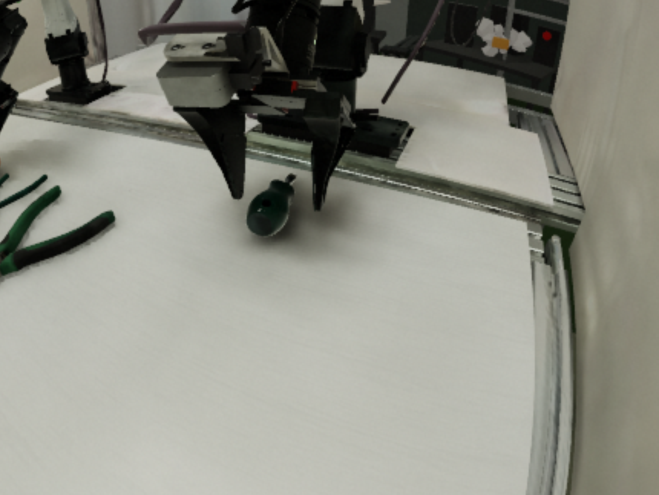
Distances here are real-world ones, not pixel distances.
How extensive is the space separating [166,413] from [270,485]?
0.250ft

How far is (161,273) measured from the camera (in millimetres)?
291

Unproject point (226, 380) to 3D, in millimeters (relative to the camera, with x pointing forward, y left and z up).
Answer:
(224, 64, -85)

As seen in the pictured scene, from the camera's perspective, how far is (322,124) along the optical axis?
0.787 ft

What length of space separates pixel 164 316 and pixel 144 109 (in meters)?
0.46

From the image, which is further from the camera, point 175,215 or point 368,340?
point 175,215

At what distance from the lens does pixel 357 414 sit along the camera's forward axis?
0.21m

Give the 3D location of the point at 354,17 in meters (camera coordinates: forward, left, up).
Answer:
(0.361, -0.029, 0.249)

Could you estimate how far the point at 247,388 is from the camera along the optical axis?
22.1 cm

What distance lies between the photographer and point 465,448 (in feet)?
0.63

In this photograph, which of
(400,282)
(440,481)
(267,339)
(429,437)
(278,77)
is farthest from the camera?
(400,282)

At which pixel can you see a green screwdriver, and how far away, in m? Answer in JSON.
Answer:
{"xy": [279, 198], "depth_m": 0.323}

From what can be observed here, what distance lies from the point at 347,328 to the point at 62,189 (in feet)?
1.24

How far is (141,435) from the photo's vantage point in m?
0.19

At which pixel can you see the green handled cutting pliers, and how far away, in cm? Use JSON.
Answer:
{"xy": [78, 236], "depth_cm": 30.1}

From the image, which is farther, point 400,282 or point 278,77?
point 400,282

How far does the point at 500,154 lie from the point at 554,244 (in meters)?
0.15

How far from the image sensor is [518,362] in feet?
0.78

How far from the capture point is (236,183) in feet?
1.07
